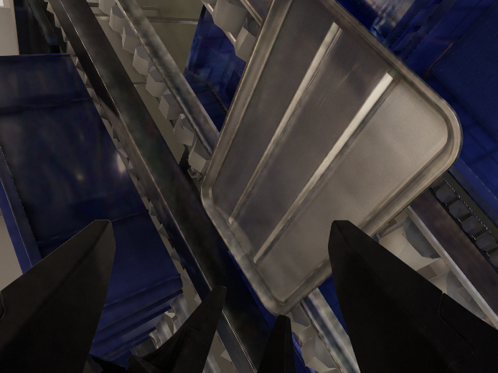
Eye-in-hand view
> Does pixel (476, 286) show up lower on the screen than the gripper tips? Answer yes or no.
Yes
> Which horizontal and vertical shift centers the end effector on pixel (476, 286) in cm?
14.0 centimetres right, then 9.3 centimetres down
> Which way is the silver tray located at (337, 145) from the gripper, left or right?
Right
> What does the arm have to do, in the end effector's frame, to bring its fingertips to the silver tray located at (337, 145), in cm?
7.4 centimetres right, then 4.2 centimetres down, then 14.5 centimetres forward
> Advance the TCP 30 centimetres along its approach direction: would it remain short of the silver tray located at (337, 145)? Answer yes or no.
No
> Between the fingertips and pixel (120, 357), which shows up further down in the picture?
Pixel (120, 357)
